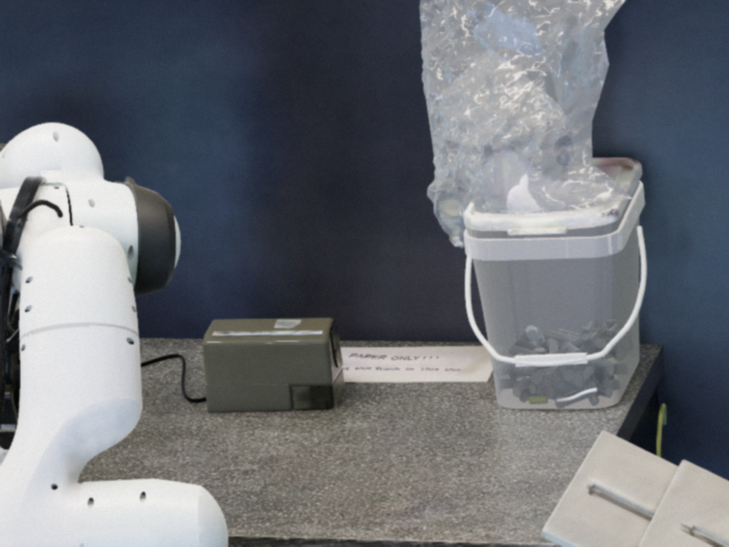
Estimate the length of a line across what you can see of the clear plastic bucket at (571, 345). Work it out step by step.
Physical size ≈ 21.8 cm
Edge pixels: (465, 299), (644, 293)
Size in the image = √((644 - 465)² + (299 - 293)²) = 179 px
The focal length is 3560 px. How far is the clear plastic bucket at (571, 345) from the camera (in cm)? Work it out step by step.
Depth = focal length × physical size / size in the image = 3560 × 21.8 / 179 = 433.6 cm
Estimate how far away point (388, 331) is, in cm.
452.5
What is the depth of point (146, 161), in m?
4.53
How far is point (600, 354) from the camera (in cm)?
420.3
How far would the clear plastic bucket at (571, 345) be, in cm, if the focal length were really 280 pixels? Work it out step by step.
Depth = focal length × physical size / size in the image = 280 × 21.8 / 179 = 34.1 cm
